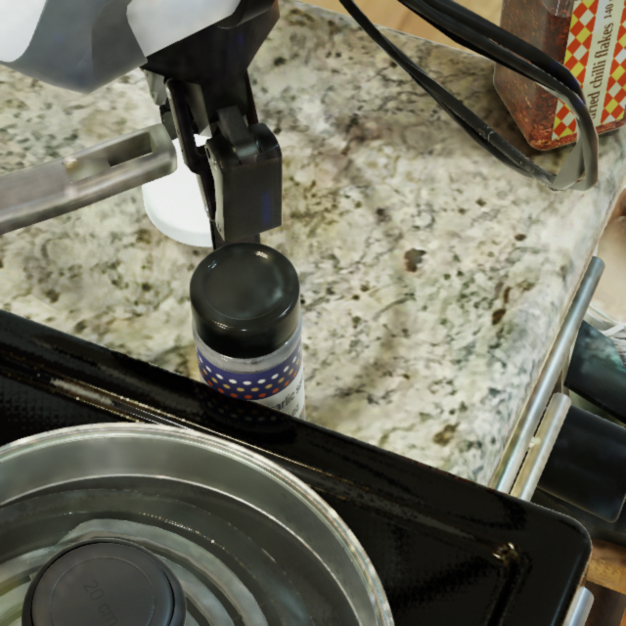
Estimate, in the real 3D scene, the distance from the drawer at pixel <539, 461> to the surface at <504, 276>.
distance from the drawer at pixel <539, 461> to the surface at <504, 276> is roughly 20.6 centimetres

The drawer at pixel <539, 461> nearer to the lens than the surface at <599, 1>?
No.

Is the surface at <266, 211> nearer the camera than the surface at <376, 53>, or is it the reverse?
Comparing the surface at <266, 211> with the surface at <376, 53>, the nearer to the camera is the surface at <266, 211>.

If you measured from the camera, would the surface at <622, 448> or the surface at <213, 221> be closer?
For the surface at <622, 448> versus the surface at <213, 221>, closer to the camera is the surface at <213, 221>.

